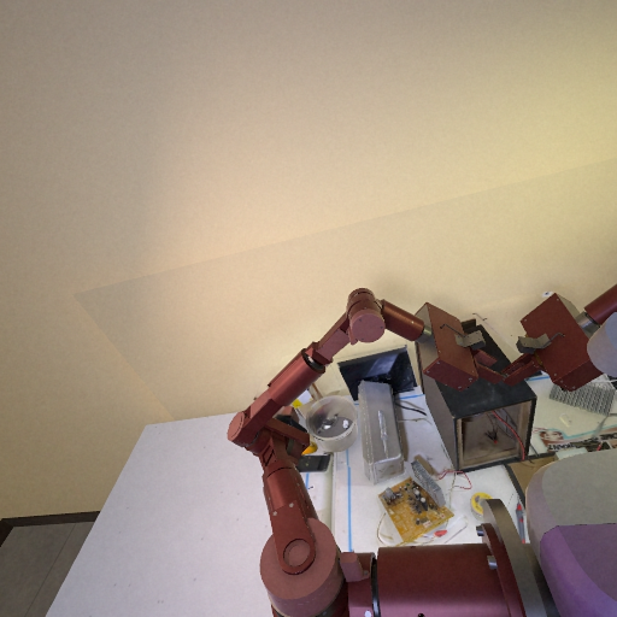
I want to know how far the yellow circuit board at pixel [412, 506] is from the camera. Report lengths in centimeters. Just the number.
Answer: 82.9
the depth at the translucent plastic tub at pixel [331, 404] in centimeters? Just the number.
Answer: 108.9
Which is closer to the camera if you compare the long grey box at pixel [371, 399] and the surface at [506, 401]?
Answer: surface at [506, 401]
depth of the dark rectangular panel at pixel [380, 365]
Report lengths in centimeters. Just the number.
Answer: 106.0
